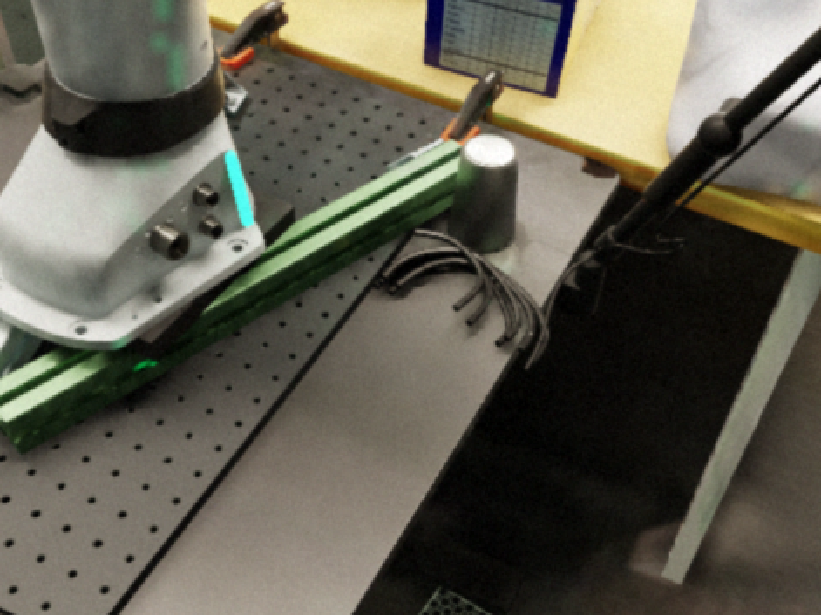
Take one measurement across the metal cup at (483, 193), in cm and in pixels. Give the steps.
Real size ~ 5.5 cm
Endpoints: (455, 192), (517, 195)
Size in pixels = sqrt((517 - 455)**2 + (195 - 192)**2) = 62 px
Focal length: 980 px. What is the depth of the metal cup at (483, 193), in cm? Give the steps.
Distance from the camera = focal length * real size / size in pixels = 980 * 5.5 / 62 = 86.9 cm
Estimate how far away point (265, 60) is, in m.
1.068
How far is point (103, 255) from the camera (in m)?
0.672
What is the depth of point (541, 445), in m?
1.678
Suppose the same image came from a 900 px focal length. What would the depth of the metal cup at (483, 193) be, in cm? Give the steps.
Distance from the camera = focal length * real size / size in pixels = 900 * 5.5 / 62 = 79.8 cm
